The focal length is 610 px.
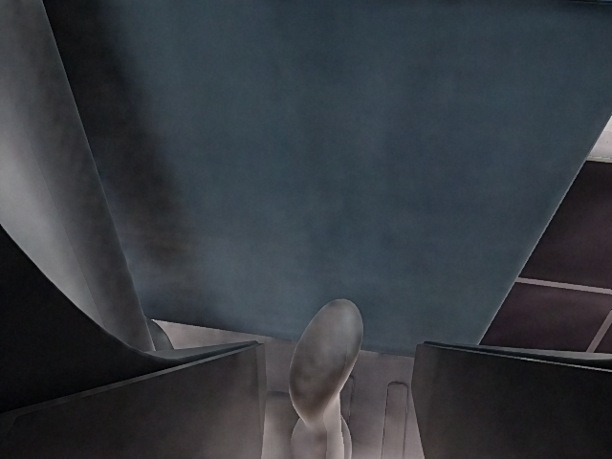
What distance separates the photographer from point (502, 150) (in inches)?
3.85

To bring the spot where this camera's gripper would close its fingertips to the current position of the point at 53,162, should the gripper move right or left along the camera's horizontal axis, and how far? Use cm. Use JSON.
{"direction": "left", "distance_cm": 4.1}

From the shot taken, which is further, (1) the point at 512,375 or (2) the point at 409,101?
(2) the point at 409,101

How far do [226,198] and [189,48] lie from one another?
3.5cm

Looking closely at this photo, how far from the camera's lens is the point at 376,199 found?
113 mm

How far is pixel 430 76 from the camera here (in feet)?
0.291

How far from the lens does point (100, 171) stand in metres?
0.120

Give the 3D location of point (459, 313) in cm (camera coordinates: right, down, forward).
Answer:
(3.5, 1.9, 14.0)

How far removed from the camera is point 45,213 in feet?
0.283

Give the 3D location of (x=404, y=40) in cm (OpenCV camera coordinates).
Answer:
(1.4, -2.6, 8.5)

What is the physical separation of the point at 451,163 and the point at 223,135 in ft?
0.130

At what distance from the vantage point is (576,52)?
0.268ft

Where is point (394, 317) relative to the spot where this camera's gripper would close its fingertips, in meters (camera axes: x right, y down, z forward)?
(0.015, -0.003, 0.035)

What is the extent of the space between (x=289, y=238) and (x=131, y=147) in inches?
1.44

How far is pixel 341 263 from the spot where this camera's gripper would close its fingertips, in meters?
0.026

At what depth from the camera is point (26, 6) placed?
0.072m

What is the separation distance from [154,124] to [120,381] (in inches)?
3.08

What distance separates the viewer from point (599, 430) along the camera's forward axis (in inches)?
1.79

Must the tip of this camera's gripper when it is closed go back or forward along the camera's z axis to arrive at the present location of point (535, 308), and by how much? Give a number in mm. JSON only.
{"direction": "forward", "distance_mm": 75}

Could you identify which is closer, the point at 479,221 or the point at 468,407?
the point at 468,407

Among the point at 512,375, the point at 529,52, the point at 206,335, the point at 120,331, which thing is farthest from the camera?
the point at 206,335

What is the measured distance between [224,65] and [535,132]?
4.9 centimetres

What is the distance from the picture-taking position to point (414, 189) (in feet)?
0.357

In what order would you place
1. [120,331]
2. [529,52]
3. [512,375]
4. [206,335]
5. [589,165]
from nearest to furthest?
[512,375], [529,52], [120,331], [589,165], [206,335]

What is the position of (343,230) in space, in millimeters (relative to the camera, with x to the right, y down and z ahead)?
(8, 0, 122)

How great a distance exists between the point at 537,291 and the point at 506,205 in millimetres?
83

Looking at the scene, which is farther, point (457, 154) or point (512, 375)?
point (457, 154)
